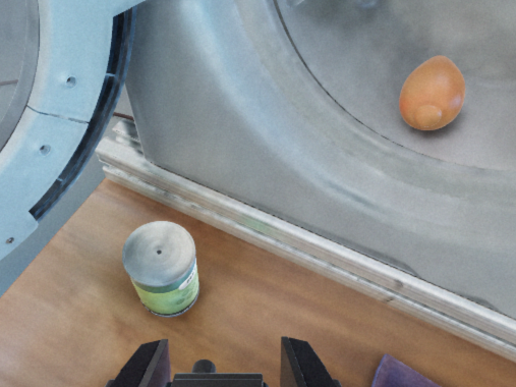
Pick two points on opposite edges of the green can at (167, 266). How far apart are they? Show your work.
Physical size ≈ 4.2 cm
Edge pixels: (133, 284), (195, 253)
Apparent size = √((195 − 133)² + (284 − 253)²) = 69 px
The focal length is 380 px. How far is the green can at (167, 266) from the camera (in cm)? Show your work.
Depth = focal length × physical size / apparent size = 380 × 4.2 / 69 = 23.1 cm
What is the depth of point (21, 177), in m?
0.162
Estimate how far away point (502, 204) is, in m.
0.206
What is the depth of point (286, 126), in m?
0.215
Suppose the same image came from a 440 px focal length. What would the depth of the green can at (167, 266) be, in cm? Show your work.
Depth = focal length × physical size / apparent size = 440 × 4.2 / 69 = 26.8 cm
